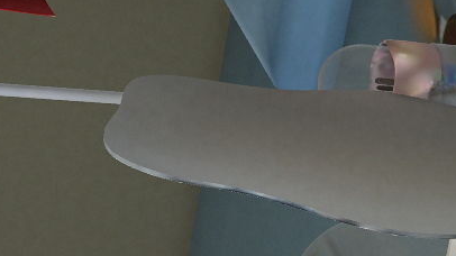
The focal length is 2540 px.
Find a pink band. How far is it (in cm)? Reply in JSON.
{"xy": [423, 58], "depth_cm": 289.4}
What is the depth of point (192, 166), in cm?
252.8
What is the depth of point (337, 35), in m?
4.349
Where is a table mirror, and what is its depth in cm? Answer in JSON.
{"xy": [334, 154], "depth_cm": 264.3}
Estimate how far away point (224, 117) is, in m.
2.687
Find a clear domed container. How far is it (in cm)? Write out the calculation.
Pixel: (373, 65)
Edge pixels: (322, 66), (395, 68)
Span in the image = sqrt((395 - 322)^2 + (68 - 66)^2) = 73 px
True span ≈ 8.4 cm
Distance from the camera = focal length * true span / span in the image = 2540 * 8.4 / 73 = 292.3 cm
